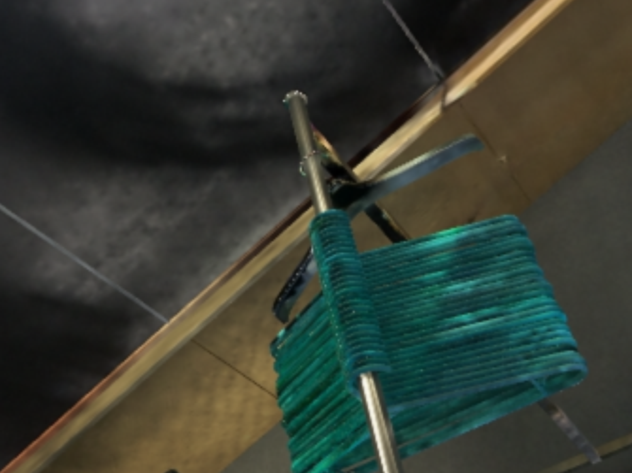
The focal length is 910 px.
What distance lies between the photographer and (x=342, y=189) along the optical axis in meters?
1.341

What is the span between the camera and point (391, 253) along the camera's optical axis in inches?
50.40

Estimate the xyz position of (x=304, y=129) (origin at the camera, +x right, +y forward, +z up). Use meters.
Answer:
(-0.016, 1.324, 0.157)

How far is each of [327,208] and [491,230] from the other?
23.4 centimetres

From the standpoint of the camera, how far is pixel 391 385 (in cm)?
115.0

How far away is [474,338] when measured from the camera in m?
1.175

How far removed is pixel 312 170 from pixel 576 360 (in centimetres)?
42.4

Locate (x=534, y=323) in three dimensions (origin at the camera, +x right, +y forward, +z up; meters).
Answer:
(0.276, 1.177, -0.109)

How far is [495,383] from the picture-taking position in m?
1.131

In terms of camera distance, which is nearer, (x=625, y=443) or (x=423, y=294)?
(x=423, y=294)

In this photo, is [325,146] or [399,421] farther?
[325,146]

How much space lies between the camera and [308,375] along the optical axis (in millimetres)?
1295

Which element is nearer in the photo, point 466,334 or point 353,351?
point 353,351

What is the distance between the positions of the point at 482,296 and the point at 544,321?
0.274ft

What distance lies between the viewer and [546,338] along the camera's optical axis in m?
1.163

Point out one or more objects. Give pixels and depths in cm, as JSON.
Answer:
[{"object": "teal hanger", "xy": [476, 423], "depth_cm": 119.8}]

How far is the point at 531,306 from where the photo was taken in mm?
1192

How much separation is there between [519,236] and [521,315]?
0.133 m
